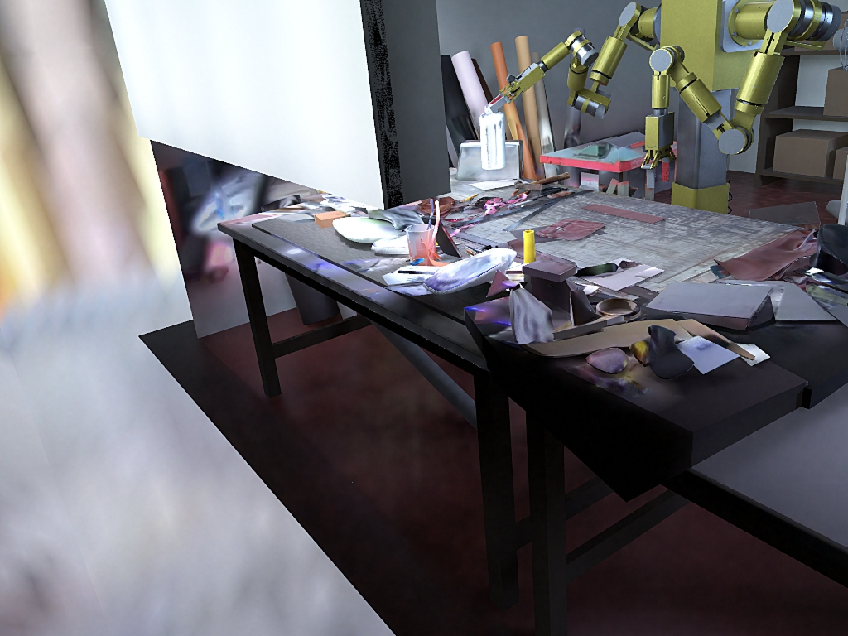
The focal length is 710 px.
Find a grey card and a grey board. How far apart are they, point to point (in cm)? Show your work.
Grey card: at (791, 309), depth ≈ 149.9 cm
Grey board: at (697, 301), depth ≈ 159.5 cm
Difference across the image ≈ 16.2 cm
Depth difference = 159.5 - 149.9 = 9.6 cm
Straight-line distance = sqrt(difference across the image^2 + depth difference^2) = sqrt(16.2^2 + 9.6^2) = 18.8 cm
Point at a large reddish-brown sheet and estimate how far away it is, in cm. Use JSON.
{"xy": [749, 266], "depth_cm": 178.0}
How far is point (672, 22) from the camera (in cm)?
230.3
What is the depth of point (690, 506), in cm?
215.0
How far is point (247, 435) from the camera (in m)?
2.77
